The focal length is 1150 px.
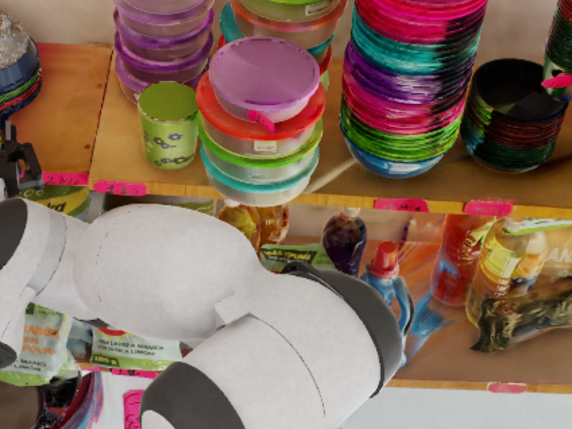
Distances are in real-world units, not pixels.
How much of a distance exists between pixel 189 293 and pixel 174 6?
644 millimetres

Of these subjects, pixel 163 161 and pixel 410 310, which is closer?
pixel 163 161

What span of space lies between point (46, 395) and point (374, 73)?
2.856 feet

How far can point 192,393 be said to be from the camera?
79.8 centimetres

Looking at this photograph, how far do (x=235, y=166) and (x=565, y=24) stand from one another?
42.1 cm

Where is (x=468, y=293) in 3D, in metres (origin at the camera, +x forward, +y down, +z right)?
(1.790, 0.122, 0.284)

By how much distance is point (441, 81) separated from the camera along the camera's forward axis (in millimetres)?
1314

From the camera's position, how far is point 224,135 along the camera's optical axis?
132.4 centimetres

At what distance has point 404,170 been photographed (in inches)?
55.79

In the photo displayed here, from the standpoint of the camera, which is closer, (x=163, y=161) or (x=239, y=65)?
(x=239, y=65)

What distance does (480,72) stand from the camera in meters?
1.46

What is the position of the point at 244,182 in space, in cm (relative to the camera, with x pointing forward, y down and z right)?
(137.6, -3.8, -4.9)

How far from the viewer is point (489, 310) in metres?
1.72

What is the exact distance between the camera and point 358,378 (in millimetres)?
854

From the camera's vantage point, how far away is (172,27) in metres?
1.43

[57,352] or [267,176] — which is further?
[57,352]

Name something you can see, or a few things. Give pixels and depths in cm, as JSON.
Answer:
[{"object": "stacked bowls", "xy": [412, 27], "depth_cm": 125.0}]

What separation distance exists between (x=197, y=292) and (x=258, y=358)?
2.81 inches
